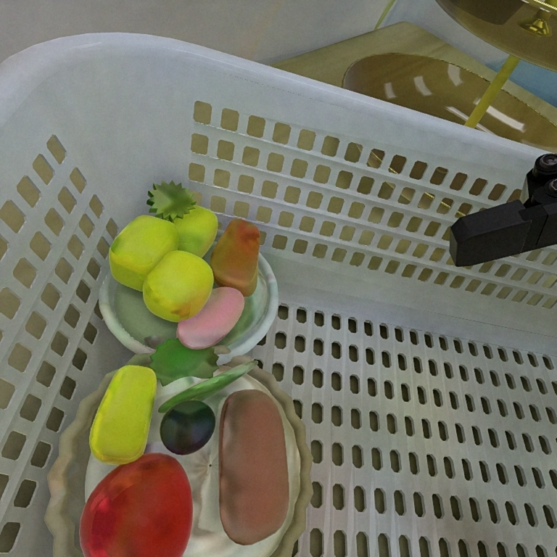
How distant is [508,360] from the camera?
0.674 feet

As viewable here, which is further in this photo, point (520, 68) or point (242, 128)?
point (520, 68)

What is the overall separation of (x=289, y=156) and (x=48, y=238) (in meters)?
0.094

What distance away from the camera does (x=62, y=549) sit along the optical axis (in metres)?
0.086

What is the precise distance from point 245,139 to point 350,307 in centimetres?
10.3

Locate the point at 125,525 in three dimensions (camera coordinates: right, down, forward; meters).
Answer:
(-0.032, 0.052, 0.074)

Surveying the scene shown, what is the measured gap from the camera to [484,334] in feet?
0.681

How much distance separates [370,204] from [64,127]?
4.79 inches

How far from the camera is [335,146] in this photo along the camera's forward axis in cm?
30.0

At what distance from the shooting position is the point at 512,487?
0.543ft

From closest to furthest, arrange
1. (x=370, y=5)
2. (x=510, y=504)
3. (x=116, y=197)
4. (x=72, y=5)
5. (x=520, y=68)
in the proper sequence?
(x=116, y=197) → (x=510, y=504) → (x=72, y=5) → (x=370, y=5) → (x=520, y=68)

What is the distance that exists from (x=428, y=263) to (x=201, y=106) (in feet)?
0.710

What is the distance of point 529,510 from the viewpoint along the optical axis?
167mm

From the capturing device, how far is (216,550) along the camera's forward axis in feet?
0.300

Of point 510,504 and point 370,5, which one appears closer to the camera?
point 510,504

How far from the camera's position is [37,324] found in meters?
0.158

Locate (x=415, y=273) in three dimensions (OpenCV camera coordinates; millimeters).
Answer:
(72, -3, 183)
